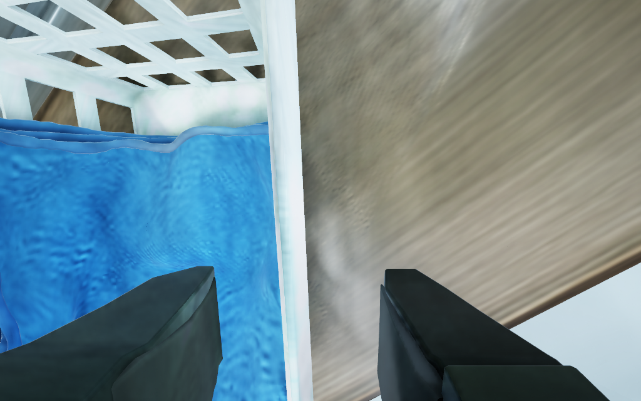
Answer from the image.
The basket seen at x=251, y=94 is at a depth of 4.4 inches.
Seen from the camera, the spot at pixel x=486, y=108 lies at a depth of 3.9 inches.
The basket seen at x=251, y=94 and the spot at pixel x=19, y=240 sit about 3.0 inches from each other.
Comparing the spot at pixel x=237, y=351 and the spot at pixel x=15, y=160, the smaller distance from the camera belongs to the spot at pixel x=15, y=160.
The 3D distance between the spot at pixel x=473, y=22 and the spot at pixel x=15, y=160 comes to 4.9 inches.
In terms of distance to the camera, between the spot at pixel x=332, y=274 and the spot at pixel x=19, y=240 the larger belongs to the spot at pixel x=332, y=274.
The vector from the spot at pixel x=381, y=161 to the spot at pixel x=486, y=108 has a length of 1.3 inches.
